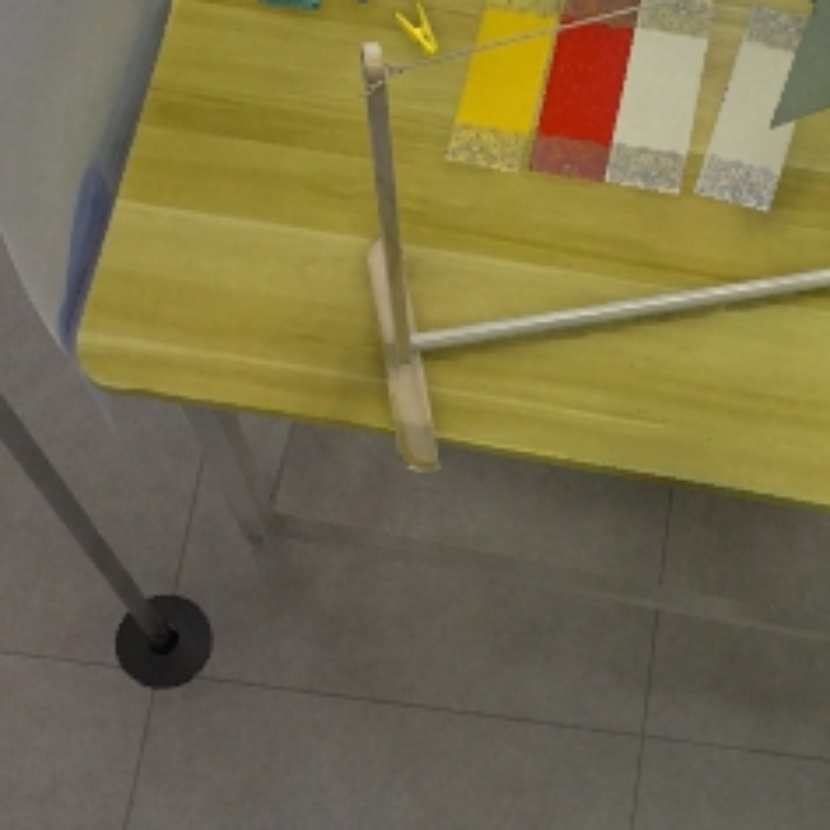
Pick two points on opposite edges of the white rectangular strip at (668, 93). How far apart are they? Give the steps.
Actual size ~ 6.8 cm
Edges: (623, 85), (696, 98)
Apparent size = sqrt((696 - 623)**2 + (98 - 85)**2) = 74 px
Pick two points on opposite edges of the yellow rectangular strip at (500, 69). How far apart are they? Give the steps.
Actual size ~ 6.9 cm
Edges: (470, 61), (541, 80)
Apparent size = sqrt((541 - 470)**2 + (80 - 61)**2) = 73 px
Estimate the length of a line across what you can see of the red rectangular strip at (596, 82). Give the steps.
Actual size ~ 6.9 cm
Edges: (550, 73), (623, 88)
Apparent size = sqrt((623 - 550)**2 + (88 - 73)**2) = 75 px
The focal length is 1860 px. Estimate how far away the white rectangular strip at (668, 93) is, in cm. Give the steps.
Depth = focal length * actual size / apparent size = 1860 * 6.8 / 74 = 170.9 cm
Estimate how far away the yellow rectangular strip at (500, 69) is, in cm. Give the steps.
Depth = focal length * actual size / apparent size = 1860 * 6.9 / 73 = 175.8 cm
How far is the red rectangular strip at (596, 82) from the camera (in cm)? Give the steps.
Depth = focal length * actual size / apparent size = 1860 * 6.9 / 75 = 171.1 cm
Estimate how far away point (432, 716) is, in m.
2.264
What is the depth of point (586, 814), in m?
2.219
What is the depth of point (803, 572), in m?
2.319
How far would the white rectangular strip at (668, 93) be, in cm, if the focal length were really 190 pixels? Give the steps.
Depth = focal length * actual size / apparent size = 190 * 6.8 / 74 = 17.5 cm
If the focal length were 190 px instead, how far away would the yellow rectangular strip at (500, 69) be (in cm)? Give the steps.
Depth = focal length * actual size / apparent size = 190 * 6.9 / 73 = 18.0 cm
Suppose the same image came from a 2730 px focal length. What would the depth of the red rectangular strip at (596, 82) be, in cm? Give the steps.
Depth = focal length * actual size / apparent size = 2730 * 6.9 / 75 = 251.2 cm
